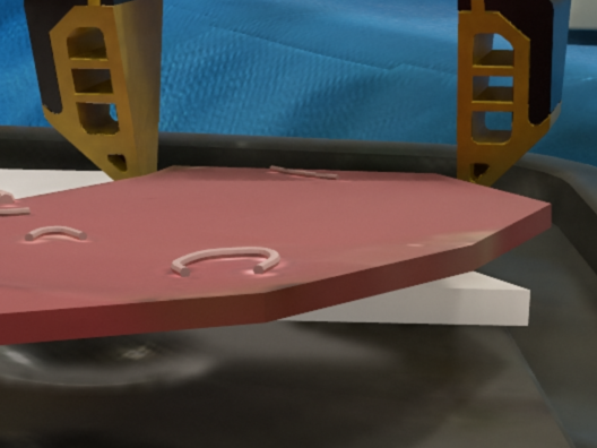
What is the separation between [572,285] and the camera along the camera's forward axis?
2.619 feet

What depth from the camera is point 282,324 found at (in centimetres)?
68.9

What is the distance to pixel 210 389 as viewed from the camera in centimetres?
62.0

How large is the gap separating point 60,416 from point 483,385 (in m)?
0.111

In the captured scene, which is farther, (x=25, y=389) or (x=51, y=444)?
(x=25, y=389)

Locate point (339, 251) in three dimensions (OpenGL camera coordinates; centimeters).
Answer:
(0.9, -0.6, -56.1)

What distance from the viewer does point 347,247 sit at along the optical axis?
56.8 centimetres

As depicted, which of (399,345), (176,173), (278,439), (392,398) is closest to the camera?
(278,439)

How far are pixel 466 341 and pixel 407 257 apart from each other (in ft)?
0.437

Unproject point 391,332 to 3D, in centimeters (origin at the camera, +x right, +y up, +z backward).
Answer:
(2.5, -2.9, -68.6)

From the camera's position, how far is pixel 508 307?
2.289 feet

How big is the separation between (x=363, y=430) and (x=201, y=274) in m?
0.081

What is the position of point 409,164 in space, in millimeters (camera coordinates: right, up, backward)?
(40, 21, -917)

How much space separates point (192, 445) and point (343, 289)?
0.067 meters

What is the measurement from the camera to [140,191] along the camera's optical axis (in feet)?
2.225

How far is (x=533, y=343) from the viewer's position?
0.723m

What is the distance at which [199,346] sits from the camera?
0.663 meters

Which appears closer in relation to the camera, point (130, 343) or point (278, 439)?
point (278, 439)

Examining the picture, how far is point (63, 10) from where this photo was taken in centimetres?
70.0

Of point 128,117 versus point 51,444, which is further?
point 128,117

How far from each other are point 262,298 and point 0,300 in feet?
0.168

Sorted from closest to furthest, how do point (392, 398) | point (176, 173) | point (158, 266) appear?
point (158, 266) < point (392, 398) < point (176, 173)

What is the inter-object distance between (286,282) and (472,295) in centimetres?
18.6
